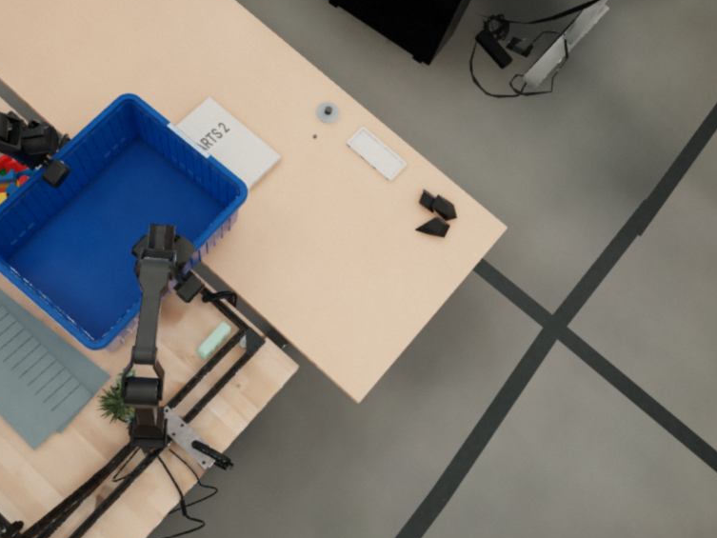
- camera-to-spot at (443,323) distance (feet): 9.6
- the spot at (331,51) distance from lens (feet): 10.7
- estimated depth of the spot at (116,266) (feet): 6.2
